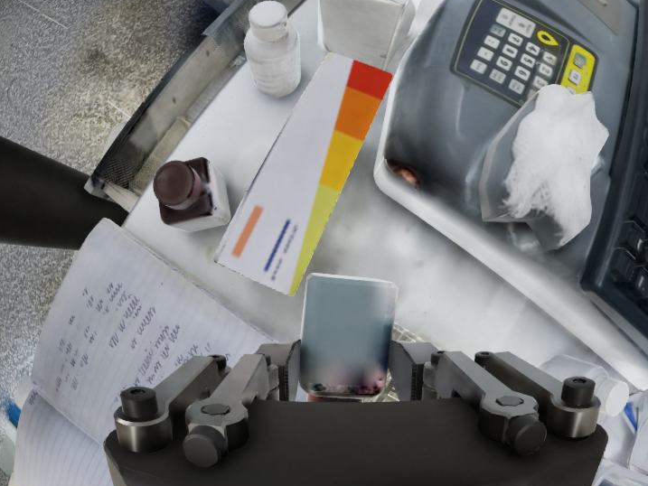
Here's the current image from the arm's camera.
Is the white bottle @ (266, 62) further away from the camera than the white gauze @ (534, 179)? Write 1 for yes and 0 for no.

1

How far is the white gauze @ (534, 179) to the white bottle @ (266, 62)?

Just about 179mm.

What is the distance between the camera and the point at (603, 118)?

Around 190mm.

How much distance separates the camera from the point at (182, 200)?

Roughly 194mm.

